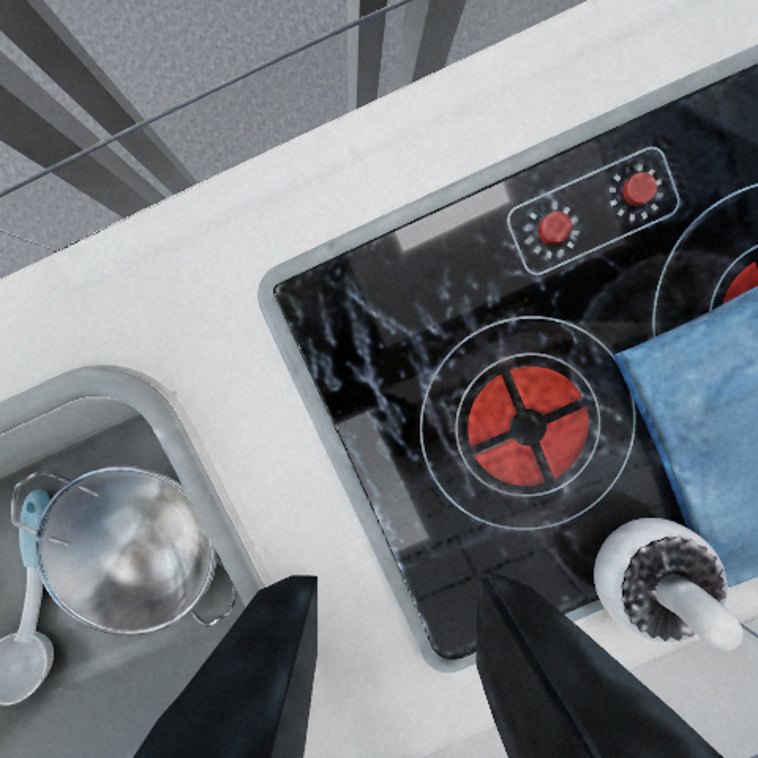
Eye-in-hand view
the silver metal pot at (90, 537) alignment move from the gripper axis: 17 cm to the left; 5 cm down
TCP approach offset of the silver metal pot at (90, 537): 12 cm
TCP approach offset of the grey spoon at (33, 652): 12 cm
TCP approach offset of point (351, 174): 7 cm
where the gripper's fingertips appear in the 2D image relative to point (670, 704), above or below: above
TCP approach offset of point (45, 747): 9 cm
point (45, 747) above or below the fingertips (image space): below
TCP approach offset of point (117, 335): 7 cm
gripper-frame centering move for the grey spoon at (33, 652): 22 cm to the left; 13 cm down
